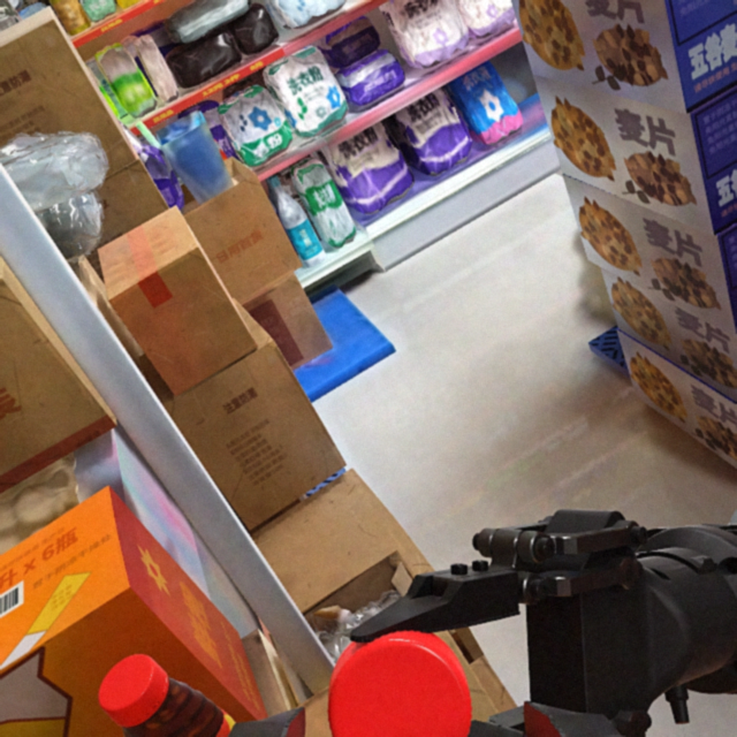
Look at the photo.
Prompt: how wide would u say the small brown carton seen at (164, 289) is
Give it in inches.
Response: Around 7.4 inches across.

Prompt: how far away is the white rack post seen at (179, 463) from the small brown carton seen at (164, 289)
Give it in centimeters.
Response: Best guess: 70.2 centimeters.

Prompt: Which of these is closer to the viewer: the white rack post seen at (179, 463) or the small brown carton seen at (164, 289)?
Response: Closer: the white rack post

